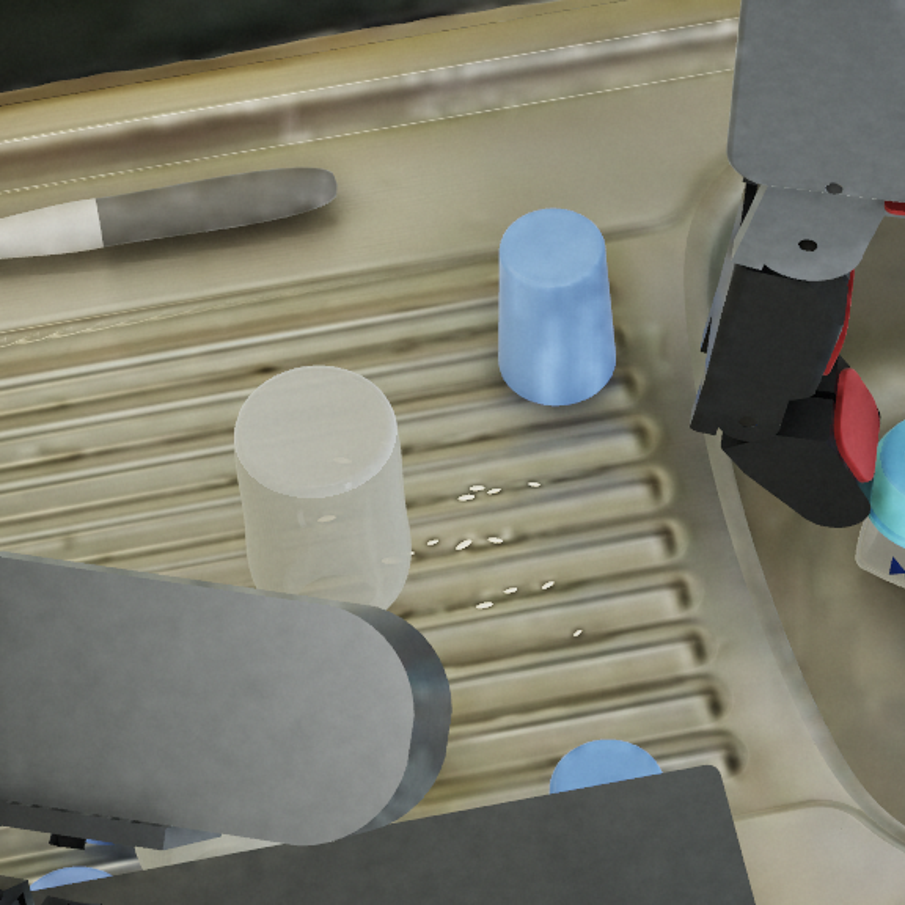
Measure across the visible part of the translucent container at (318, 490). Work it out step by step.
Actual size ≈ 5.4 cm
Endpoints: (240, 499), (403, 481)
Size in pixels = √((403 - 240)² + (499 - 481)²) = 164 px
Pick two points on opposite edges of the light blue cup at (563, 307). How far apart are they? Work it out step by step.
Actual size ≈ 3.9 cm
Endpoints: (499, 307), (611, 307)
Size in pixels = 611 - 499 = 112 px
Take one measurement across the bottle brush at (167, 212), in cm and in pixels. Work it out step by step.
Actual size ≈ 1.8 cm
Endpoints: (163, 187), (171, 237)
Size in pixels = √((171 - 163)² + (237 - 187)²) = 51 px
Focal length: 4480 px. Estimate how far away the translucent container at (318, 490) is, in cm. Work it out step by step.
Distance from the camera = focal length × actual size / size in pixels = 4480 × 5.4 / 164 = 147.5 cm
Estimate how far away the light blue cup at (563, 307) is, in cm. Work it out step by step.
Distance from the camera = focal length × actual size / size in pixels = 4480 × 3.9 / 112 = 156.0 cm
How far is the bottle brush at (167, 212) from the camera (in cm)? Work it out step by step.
Distance from the camera = focal length × actual size / size in pixels = 4480 × 1.8 / 51 = 158.1 cm
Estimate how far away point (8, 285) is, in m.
1.63
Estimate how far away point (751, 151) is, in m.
1.34
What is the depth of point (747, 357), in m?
1.42
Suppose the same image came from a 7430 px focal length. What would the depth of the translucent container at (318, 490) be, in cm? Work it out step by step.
Distance from the camera = focal length × actual size / size in pixels = 7430 × 5.4 / 164 = 244.6 cm
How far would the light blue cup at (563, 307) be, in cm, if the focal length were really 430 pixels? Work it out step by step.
Distance from the camera = focal length × actual size / size in pixels = 430 × 3.9 / 112 = 15.0 cm
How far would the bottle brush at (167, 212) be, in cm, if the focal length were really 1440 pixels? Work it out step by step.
Distance from the camera = focal length × actual size / size in pixels = 1440 × 1.8 / 51 = 50.8 cm
